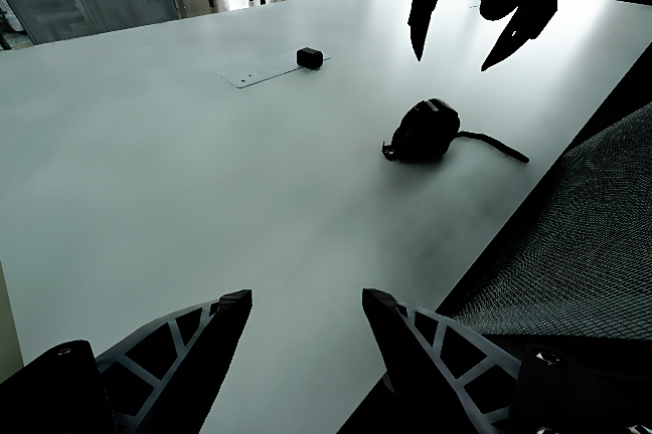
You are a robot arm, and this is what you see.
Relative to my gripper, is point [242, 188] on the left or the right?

left

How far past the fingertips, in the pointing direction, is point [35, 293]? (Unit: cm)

Roughly 16.0 cm ahead of the tips.

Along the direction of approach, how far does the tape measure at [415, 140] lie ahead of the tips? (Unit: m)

0.324 m from the fingertips.

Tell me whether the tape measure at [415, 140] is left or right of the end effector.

Right, no doubt.

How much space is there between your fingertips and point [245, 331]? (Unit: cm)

Close to 17.4 cm.

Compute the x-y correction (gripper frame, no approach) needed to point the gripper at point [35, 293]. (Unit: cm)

You'd move 28.6 cm to the left and 7.0 cm down.

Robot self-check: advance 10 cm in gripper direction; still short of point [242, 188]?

yes

